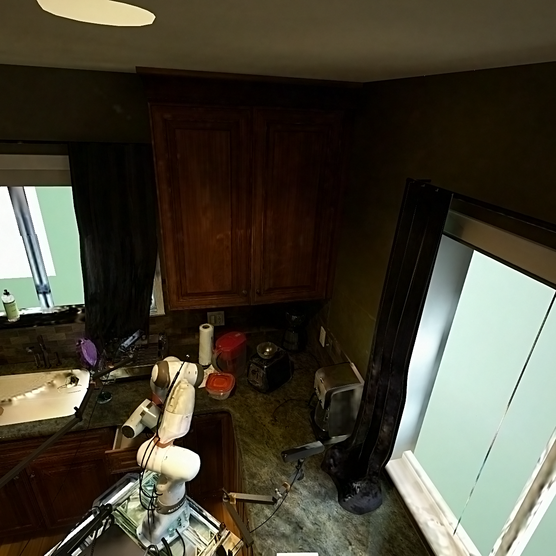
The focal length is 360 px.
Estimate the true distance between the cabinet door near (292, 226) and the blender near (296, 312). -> Estimated: 0.73 metres.
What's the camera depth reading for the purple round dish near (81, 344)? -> Looks like 2.05 metres.
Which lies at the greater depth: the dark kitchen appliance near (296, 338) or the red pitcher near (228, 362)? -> I think the dark kitchen appliance.
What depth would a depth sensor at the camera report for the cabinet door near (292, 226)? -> Its depth is about 1.91 metres.
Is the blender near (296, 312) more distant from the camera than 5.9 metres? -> No.
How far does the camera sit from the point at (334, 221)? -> Roughly 1.97 metres from the viewpoint.
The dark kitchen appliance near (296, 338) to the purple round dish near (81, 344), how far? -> Roughly 1.32 metres.
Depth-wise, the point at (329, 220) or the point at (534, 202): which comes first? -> The point at (534, 202) sits closer.
